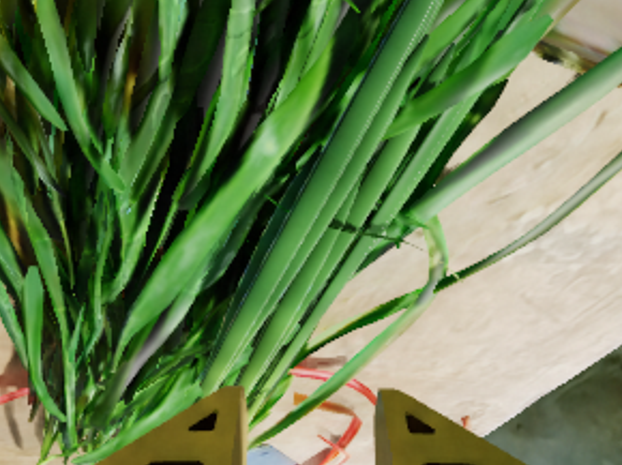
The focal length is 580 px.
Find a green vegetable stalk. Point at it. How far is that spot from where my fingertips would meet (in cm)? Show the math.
Where the fingertips would meet: pixel (310, 404), depth: about 12.0 cm
Green vegetable stalk: pixel (393, 80), depth: about 14.0 cm
Ahead = object depth - fingertip depth = 14.0 - 12.0 = 2.0 cm
Right of the fingertips: about 2.0 cm
Down from the fingertips: about -7.3 cm
Straight-line distance = sqrt(ahead^2 + right^2 + down^2) = sqrt(2.0^2 + 2.0^2 + (-7.3)^2) = 7.8 cm
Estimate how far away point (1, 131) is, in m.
0.19
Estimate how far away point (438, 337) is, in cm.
35.7
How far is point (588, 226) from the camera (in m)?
0.29
